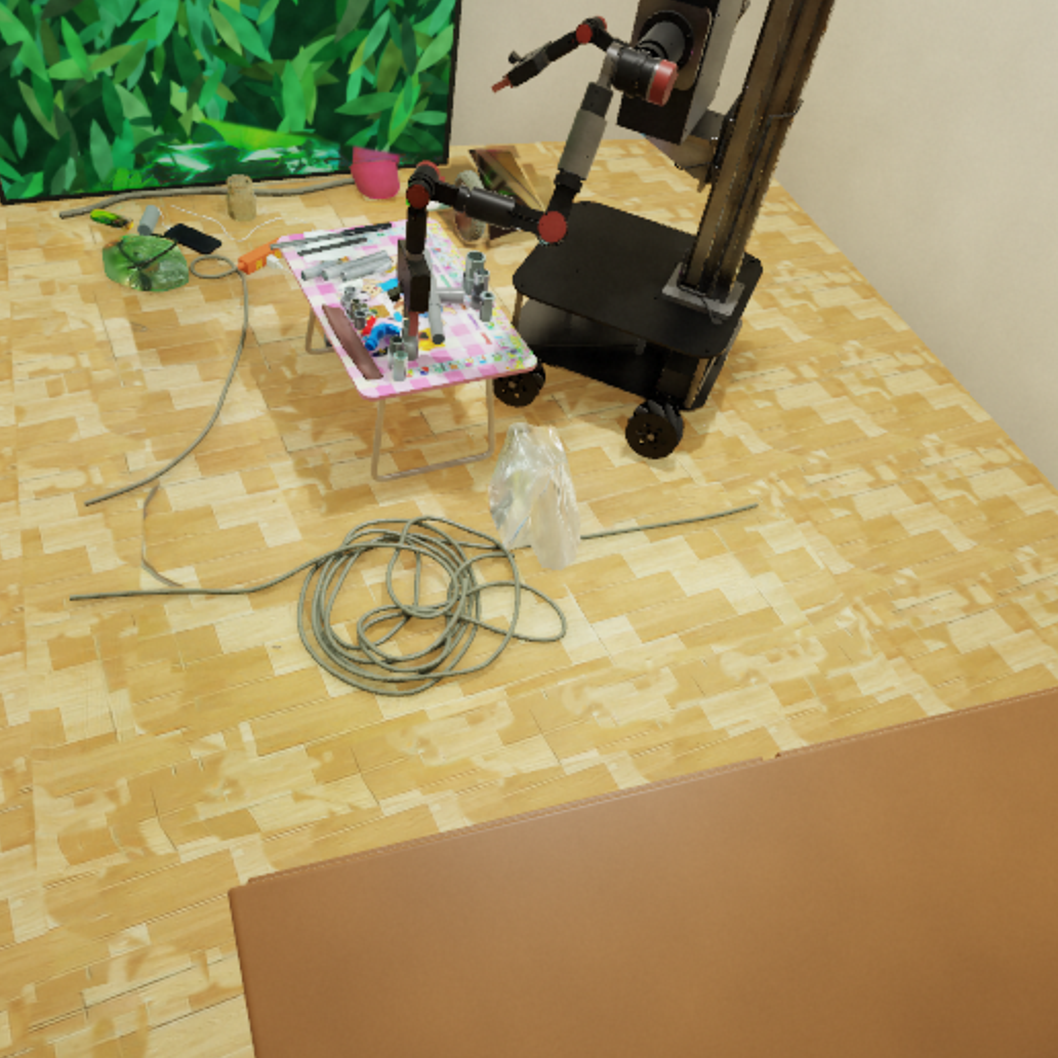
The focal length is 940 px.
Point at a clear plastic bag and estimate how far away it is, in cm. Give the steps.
Location: (527, 503)
Edge pixels: (533, 426), (533, 551)
Span in the image = 551 - 426 = 125 px
Actual span ≈ 30.6 cm
Distance = focal length · actual span / span in the image = 940 · 30.6 / 125 = 230.1 cm
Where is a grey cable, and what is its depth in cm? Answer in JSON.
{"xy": [359, 632], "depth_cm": 207.7}
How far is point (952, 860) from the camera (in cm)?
105.3
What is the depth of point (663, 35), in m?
1.891
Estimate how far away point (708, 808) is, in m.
1.058
